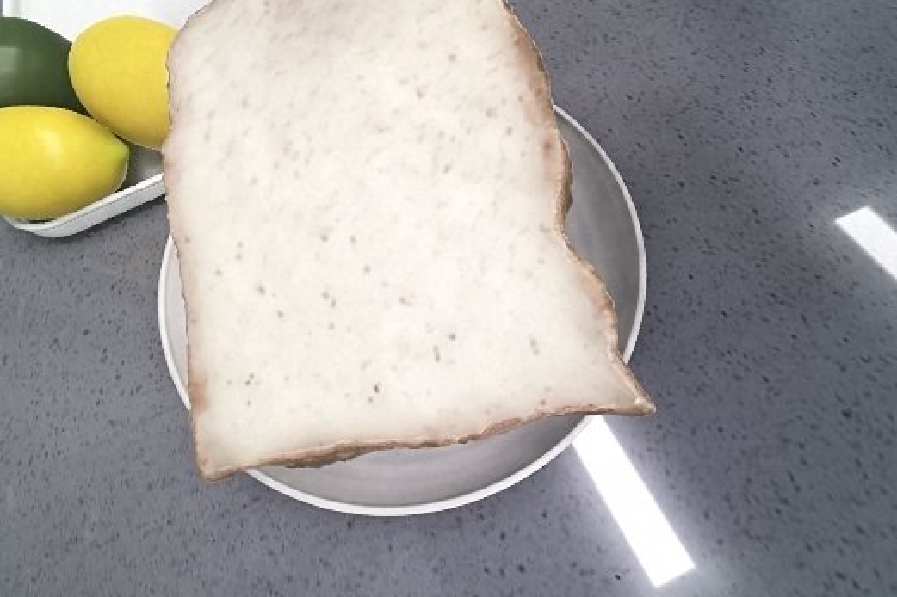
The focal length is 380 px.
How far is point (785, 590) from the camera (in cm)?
12.2
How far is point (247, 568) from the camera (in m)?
0.142
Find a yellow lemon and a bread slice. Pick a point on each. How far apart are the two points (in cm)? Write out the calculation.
Yellow lemon: at (86, 171), depth ≈ 18.3 cm
Bread slice: at (296, 143), depth ≈ 9.9 cm
Gap across the image ≈ 12.4 cm
Depth gap = 18.3 - 9.9 = 8.4 cm
Distance = √(gap across the image² + depth gap²) = √(12.4² + 8.4²) = 15.0 cm
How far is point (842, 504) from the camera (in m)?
0.128
